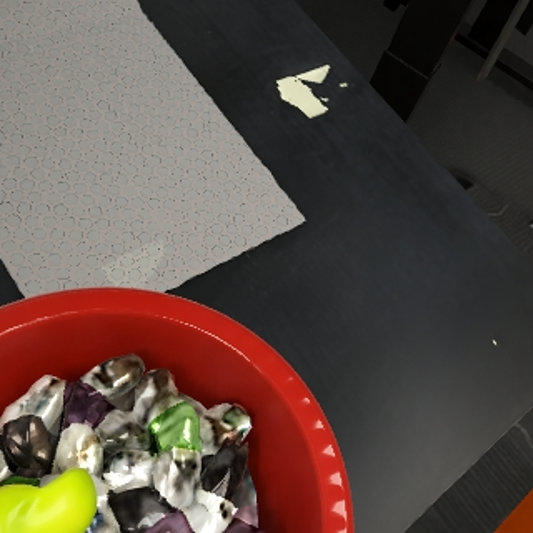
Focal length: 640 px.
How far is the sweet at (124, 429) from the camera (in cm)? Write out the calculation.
Actual span ≈ 1.7 cm
Endpoints: (95, 433), (142, 428)
Span in pixels = √((142 − 95)² + (433 − 428)²) = 47 px
Distance = focal length × actual span / span in pixels = 640 × 1.7 / 47 = 23.1 cm
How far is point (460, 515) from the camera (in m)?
1.212
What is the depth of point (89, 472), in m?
0.228
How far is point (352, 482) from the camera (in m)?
0.430
